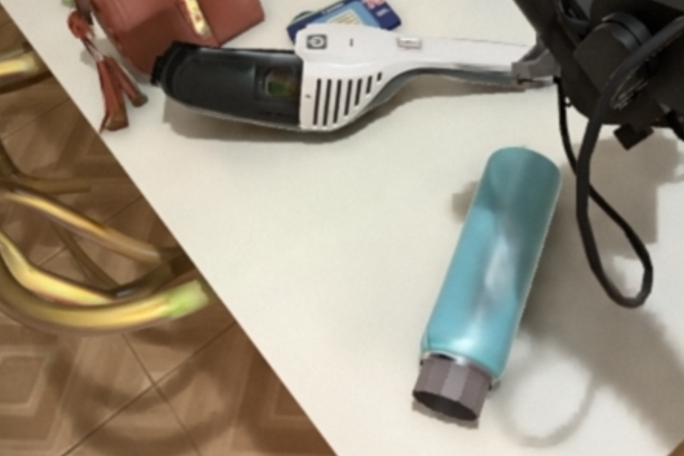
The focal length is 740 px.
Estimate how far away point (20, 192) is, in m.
0.988
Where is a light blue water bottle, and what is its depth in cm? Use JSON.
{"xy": [505, 189], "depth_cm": 65.7}
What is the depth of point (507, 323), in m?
0.598
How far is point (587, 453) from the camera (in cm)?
59.3
